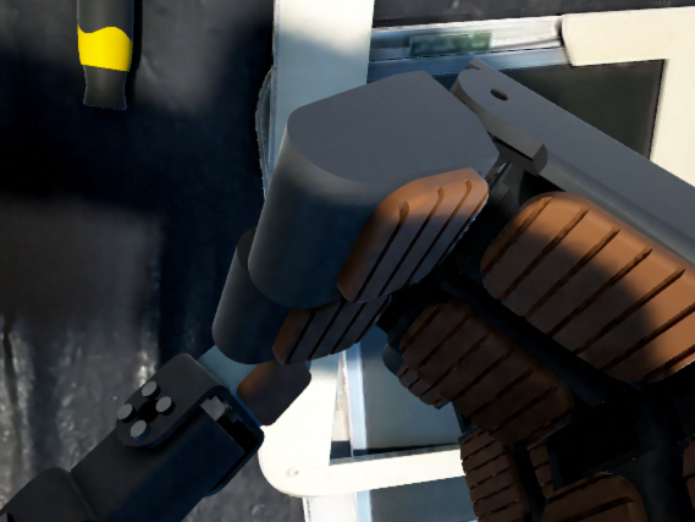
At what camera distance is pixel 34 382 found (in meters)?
0.201

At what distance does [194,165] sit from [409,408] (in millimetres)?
144

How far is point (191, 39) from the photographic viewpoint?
0.171m

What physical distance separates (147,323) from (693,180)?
24.2 centimetres

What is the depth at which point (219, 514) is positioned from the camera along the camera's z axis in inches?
9.61

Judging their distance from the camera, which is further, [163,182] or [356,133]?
[163,182]

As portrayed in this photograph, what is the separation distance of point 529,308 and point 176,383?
0.087 meters

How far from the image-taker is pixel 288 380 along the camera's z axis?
0.426 feet

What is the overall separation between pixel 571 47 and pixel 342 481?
204 millimetres

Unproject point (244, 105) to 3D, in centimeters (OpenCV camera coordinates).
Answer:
(-3.8, -5.7, 18.2)

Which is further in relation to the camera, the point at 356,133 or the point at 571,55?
the point at 571,55

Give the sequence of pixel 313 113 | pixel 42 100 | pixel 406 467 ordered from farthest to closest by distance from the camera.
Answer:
pixel 406 467, pixel 42 100, pixel 313 113

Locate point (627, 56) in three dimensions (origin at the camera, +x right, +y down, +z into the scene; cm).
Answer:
(10.8, -7.9, 19.3)

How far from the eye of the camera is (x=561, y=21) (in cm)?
18.9

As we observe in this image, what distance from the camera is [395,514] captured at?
254 mm

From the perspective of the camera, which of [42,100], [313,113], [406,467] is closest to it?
[313,113]

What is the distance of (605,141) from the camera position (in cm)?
6.3

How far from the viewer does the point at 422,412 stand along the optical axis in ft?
0.772

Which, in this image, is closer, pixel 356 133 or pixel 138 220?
pixel 356 133

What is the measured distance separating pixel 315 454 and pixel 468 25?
0.603 ft

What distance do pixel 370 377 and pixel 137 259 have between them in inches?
4.33

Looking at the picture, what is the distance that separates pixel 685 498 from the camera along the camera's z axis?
6.3cm

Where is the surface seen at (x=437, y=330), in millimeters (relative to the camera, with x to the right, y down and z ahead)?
(14, 11, 76)
